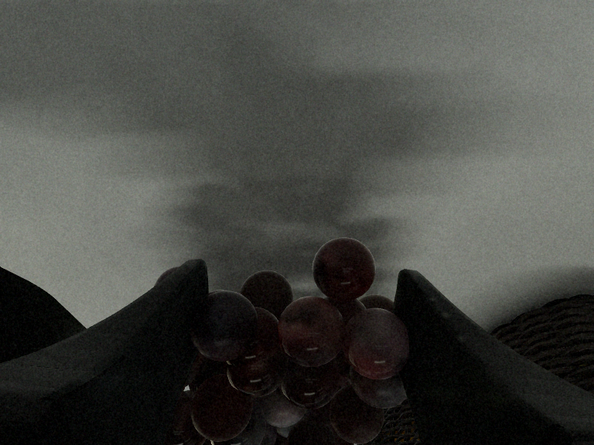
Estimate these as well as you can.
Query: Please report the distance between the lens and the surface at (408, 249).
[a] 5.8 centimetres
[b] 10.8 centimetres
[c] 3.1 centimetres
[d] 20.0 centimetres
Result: d
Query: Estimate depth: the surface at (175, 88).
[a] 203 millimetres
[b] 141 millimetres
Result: b
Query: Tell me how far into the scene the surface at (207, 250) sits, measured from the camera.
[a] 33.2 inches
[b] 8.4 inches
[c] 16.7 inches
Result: b
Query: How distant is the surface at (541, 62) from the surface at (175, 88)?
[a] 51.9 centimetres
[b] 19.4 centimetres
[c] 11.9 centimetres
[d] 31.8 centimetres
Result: c
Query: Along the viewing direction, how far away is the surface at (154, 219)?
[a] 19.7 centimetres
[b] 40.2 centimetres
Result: a
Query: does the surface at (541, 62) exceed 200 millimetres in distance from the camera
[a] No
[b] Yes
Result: a
